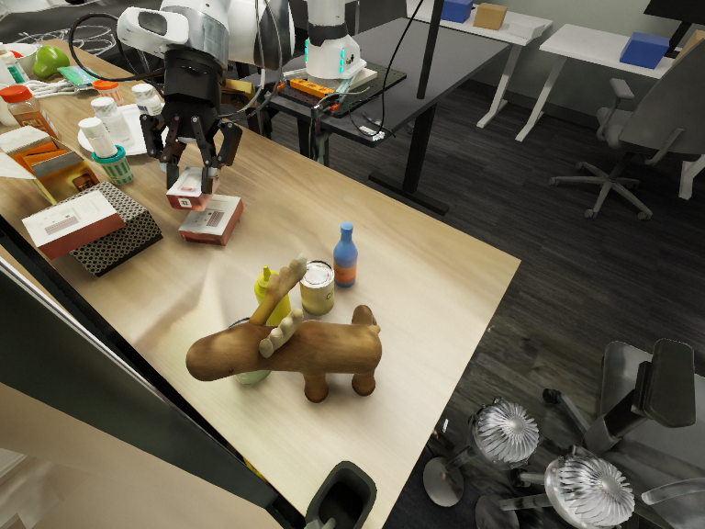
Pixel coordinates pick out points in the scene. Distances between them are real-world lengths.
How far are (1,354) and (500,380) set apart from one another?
1.630 m

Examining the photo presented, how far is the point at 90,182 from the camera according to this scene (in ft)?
1.784

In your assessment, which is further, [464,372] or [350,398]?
[464,372]

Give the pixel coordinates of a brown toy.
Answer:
[259, 348]

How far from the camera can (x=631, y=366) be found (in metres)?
1.007

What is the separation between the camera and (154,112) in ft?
2.296

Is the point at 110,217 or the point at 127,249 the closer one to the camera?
the point at 110,217

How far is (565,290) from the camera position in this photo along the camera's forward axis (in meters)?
1.843

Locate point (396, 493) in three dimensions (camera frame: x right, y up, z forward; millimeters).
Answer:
(43, -225, 325)

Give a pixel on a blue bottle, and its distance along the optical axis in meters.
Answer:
(344, 275), 0.454 meters

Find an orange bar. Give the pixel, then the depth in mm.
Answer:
[323, 94], 1013 mm

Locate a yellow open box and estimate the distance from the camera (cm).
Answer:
(72, 174), 51.8 cm

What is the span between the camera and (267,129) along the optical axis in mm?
1151

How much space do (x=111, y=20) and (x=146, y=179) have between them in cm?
147.2

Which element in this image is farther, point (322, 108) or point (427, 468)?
point (427, 468)

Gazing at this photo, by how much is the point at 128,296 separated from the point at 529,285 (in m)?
1.912

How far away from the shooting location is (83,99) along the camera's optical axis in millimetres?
812

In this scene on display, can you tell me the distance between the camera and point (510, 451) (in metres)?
0.798

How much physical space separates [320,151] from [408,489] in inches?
48.89

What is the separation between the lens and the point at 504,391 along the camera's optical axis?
1.463m

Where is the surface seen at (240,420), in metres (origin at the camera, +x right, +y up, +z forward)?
(-0.122, -0.170, 0.362)

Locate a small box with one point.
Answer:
(193, 196)
